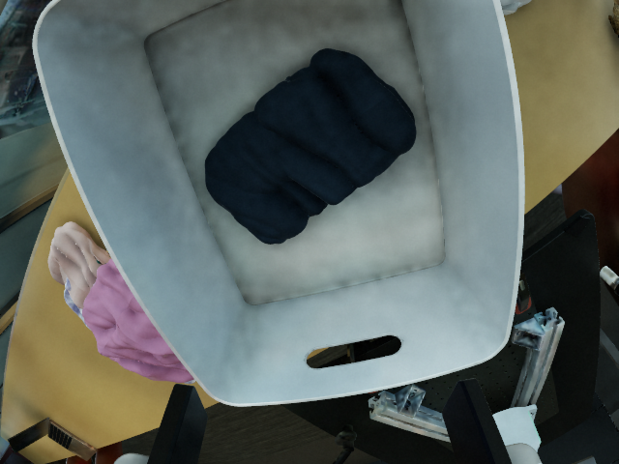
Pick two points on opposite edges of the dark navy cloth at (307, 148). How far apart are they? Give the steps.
Actual size ≈ 12.1 cm
Edge pixels: (264, 94), (346, 197)
Apparent size = √((346 - 264)² + (197 - 94)²) = 132 px
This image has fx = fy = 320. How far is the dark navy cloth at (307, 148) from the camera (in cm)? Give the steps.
Distance = focal length · actual size / apparent size = 320 · 12.1 / 132 = 29.3 cm
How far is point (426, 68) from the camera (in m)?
0.255
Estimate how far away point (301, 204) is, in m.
0.315
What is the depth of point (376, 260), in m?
0.378
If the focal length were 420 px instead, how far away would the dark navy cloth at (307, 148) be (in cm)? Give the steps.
Distance = focal length · actual size / apparent size = 420 · 12.1 / 132 = 38.5 cm
